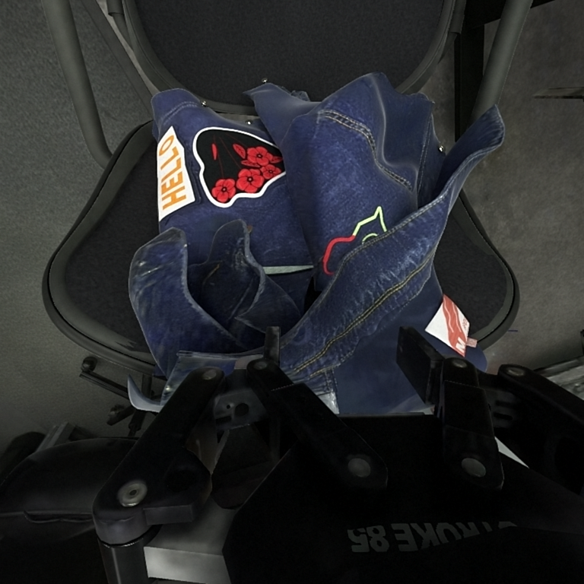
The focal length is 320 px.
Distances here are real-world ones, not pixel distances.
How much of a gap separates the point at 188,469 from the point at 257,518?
0.02 m

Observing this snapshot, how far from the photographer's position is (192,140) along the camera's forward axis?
355mm

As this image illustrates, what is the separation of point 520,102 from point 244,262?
4.075 ft

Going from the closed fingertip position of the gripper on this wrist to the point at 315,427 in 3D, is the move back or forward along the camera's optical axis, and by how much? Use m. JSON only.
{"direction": "back", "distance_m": 0.090}

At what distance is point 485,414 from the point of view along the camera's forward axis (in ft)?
0.29

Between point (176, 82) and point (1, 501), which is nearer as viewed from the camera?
point (176, 82)

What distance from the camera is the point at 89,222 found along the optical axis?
13.25 inches

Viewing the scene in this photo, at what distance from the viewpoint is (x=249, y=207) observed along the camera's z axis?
12.51 inches

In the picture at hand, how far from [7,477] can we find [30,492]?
0.12m

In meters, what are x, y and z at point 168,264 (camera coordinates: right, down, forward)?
(-0.082, -0.018, 0.208)

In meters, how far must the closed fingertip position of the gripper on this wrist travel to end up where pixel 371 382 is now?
0.11

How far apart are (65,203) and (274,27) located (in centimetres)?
96.8

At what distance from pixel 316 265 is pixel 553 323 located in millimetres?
1775

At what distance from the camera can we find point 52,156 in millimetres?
1031

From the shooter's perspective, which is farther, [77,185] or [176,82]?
[77,185]

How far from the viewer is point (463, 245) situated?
351 mm

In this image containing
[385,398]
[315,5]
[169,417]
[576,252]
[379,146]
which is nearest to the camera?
[169,417]

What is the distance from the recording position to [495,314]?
0.30 meters

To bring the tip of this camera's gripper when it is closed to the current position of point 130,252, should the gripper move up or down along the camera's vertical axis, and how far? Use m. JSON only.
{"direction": "up", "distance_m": 0.067}

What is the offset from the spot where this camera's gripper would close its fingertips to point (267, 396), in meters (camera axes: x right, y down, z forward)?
(-0.033, 0.008, -0.071)

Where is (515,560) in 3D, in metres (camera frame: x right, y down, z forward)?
(0.024, 0.029, 0.035)

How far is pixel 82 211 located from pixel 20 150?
992mm

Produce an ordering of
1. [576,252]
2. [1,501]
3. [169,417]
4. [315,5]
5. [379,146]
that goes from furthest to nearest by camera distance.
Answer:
1. [576,252]
2. [1,501]
3. [315,5]
4. [379,146]
5. [169,417]

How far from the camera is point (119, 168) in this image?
0.40 metres

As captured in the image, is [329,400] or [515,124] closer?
[329,400]

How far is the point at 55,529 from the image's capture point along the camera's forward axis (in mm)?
854

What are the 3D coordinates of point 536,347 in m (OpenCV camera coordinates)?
(1.238, 0.279, 1.596)
